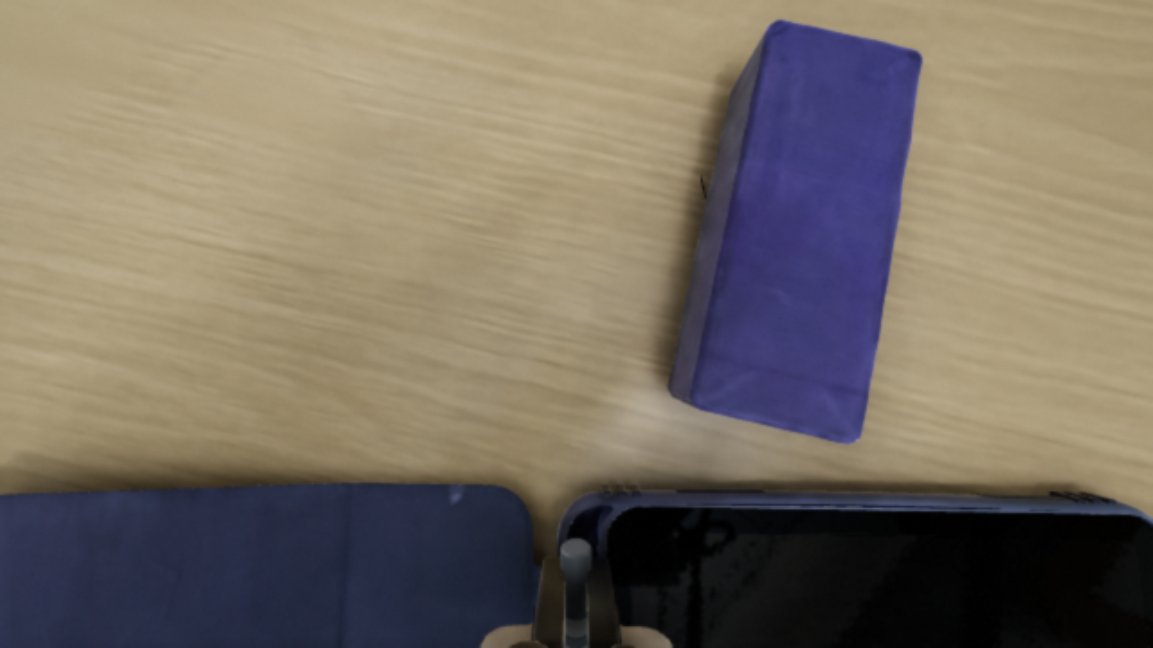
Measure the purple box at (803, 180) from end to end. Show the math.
True size: about 12.2 cm
Endpoints: (763, 424), (828, 29)
Size in pixels = sqrt((828 - 763)^2 + (424 - 29)^2) = 400 px
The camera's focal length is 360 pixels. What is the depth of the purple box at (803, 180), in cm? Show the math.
Distance = focal length * true size / size in pixels = 360 * 12.2 / 400 = 11.0 cm
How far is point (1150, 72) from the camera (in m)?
0.142
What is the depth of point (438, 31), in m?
0.145
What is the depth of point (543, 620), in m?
0.084
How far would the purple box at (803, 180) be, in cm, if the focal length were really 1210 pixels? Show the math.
Distance = focal length * true size / size in pixels = 1210 * 12.2 / 400 = 36.9 cm
